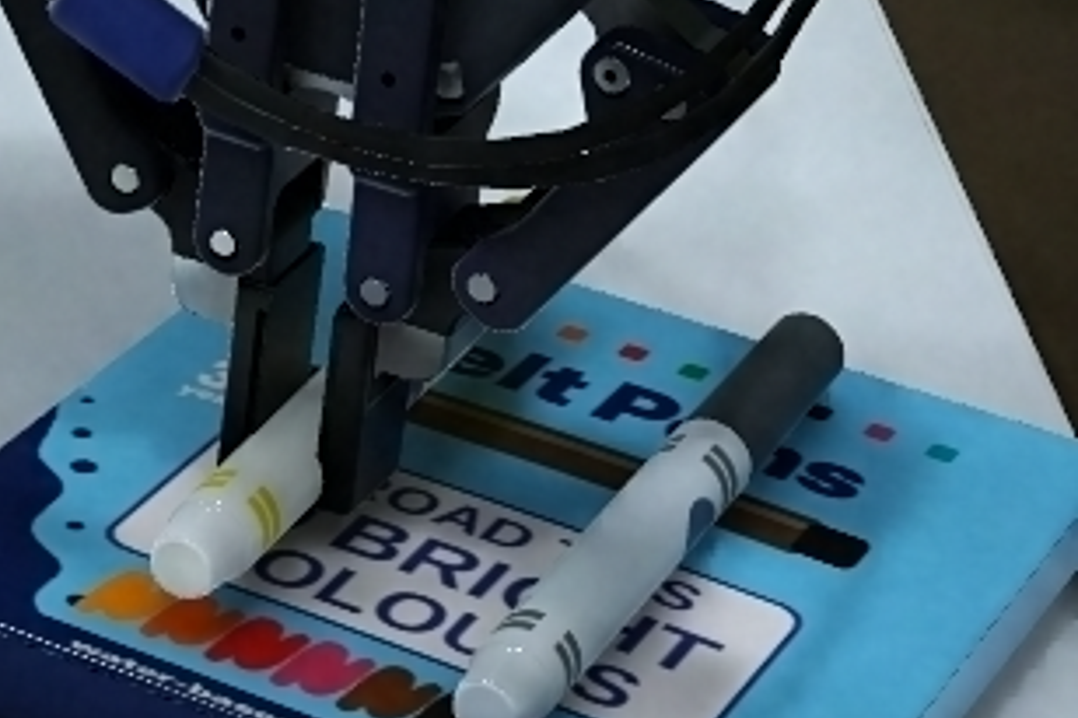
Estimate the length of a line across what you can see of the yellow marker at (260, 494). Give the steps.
Real size ~ 1.5 cm
Endpoints: (224, 459), (290, 524)
Apparent size = sqrt((290 - 224)**2 + (524 - 459)**2) = 93 px
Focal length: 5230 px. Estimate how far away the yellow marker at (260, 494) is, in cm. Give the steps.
Distance = focal length * real size / apparent size = 5230 * 1.5 / 93 = 84.4 cm
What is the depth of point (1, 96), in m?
1.032
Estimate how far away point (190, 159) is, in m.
0.837
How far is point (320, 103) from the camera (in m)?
0.836
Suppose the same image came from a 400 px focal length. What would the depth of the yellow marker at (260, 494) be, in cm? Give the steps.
Distance = focal length * real size / apparent size = 400 * 1.5 / 93 = 6.5 cm
